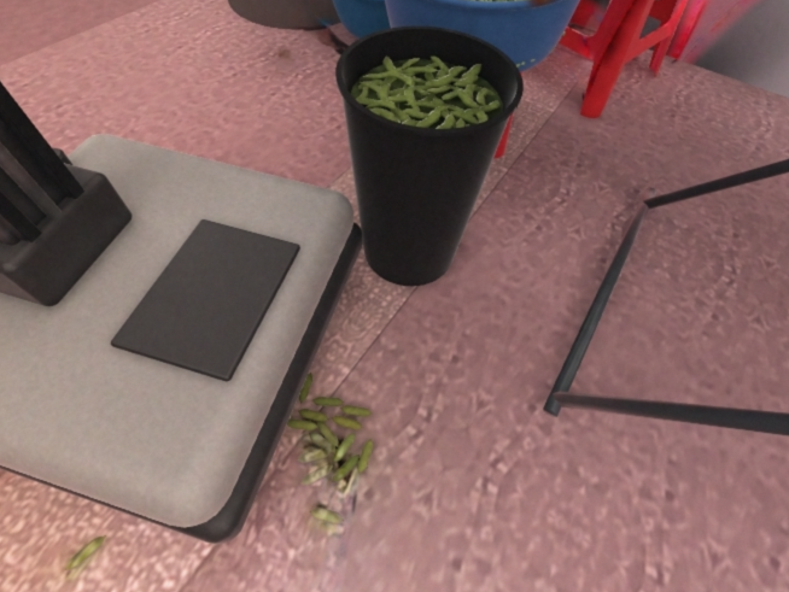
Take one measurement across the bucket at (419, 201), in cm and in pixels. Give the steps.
Real span ~ 20.3 cm
Edges: (346, 122), (483, 180)
Span in pixels = sqrt((483 - 346)**2 + (180 - 122)**2) = 149 px
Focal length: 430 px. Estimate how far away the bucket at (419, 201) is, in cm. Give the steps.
Depth = focal length * real span / span in pixels = 430 * 20.3 / 149 = 58.6 cm
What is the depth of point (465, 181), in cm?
57.2
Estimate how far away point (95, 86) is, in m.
1.093
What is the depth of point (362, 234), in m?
0.766
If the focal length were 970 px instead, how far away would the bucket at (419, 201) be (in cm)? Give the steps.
Depth = focal length * real span / span in pixels = 970 * 20.3 / 149 = 132.2 cm
